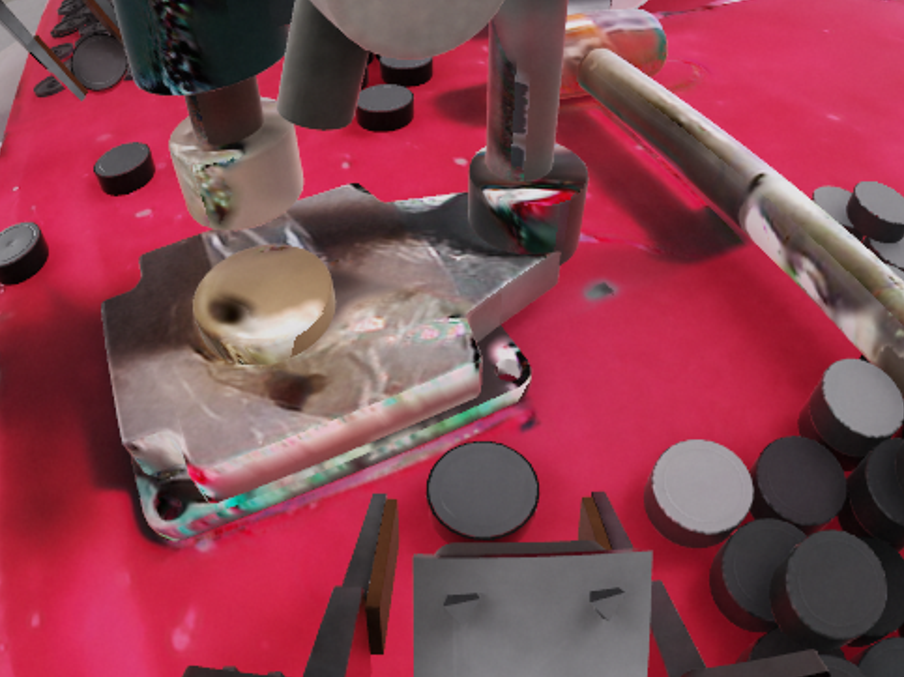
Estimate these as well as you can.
fingertips to the cap @ (874, 217) under 58 cm? True or false?
Answer: true
In the tool frame, what's the up-or-down component of the offset to the mallet @ (631, 51) from the tool axis?
Answer: 15.8 cm up in the tool frame.
Which way is the black cap @ (463, 500) from the fingertips, left or right, and how far?
Answer: 0.7 cm to the left, roughly.
Which way and how far, horizontally and vertically, to line the fingers up with point (478, 537)?
Answer: About 0.3 cm to the left and 1.1 cm down.
